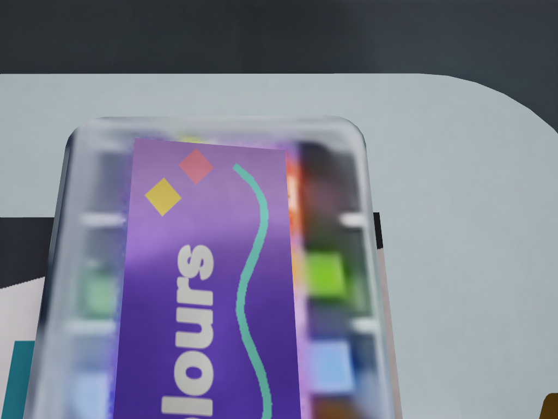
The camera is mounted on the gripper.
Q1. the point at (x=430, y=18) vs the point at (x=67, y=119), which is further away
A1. The point at (x=430, y=18)

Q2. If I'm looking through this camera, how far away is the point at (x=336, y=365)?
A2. About 0.116 m

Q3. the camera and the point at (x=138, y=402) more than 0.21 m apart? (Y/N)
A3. N

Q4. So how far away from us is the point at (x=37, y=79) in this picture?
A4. About 0.145 m

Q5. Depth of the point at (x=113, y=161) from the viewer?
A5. About 0.135 m

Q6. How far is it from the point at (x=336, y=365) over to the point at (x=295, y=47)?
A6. About 0.153 m

